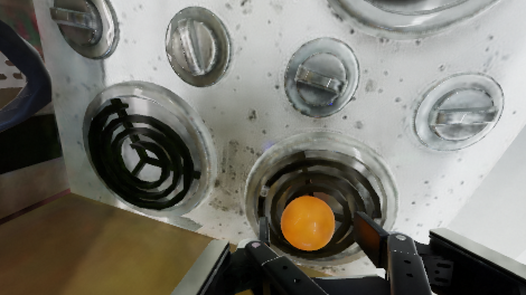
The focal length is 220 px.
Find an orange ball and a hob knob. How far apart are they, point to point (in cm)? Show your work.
Orange ball: pixel (301, 218), depth ≈ 15.7 cm
Hob knob: pixel (319, 67), depth ≈ 14.9 cm
Offset across the image ≈ 10.5 cm
Depth offset = 15.7 - 14.9 = 0.8 cm
Distance = √(offset across the image² + depth offset²) = √(10.5² + 0.8²) = 10.5 cm
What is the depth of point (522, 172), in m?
0.664
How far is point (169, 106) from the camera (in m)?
0.181
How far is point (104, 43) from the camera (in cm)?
17.6
